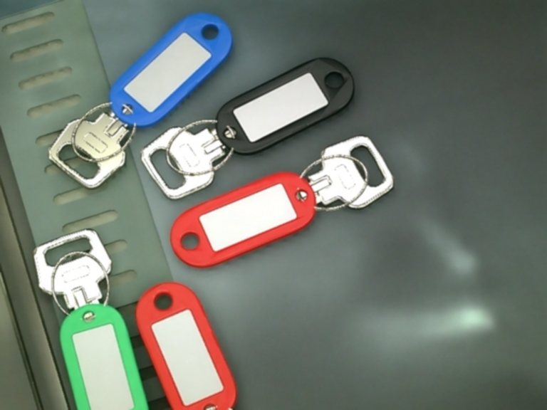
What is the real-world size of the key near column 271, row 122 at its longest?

75 mm.

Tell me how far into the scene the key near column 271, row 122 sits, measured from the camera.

615 mm.

